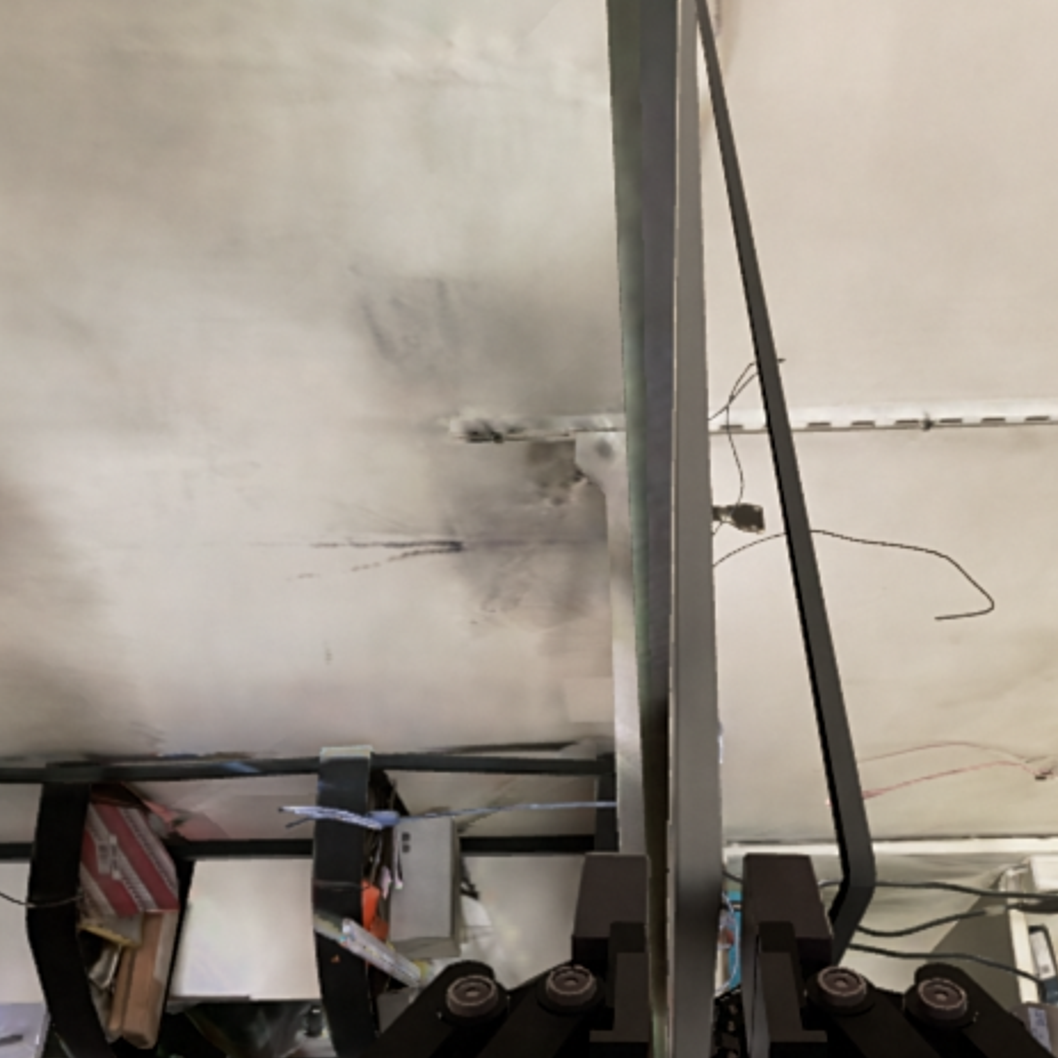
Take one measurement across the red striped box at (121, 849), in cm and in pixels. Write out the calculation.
Real size ≈ 11.0 cm
Opposite edges: (116, 806), (130, 916)
Apparent size = √((130 − 116)² + (916 − 806)²) = 111 px
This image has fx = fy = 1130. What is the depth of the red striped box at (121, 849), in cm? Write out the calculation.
Distance from the camera = focal length × real size ÷ apparent size = 1130 × 11.0 ÷ 111 = 112.0 cm
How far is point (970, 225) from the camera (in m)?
0.55
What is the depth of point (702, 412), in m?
0.20
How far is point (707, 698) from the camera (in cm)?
16.0
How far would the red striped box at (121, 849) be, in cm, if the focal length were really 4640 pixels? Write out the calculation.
Distance from the camera = focal length × real size ÷ apparent size = 4640 × 11.0 ÷ 111 = 459.8 cm
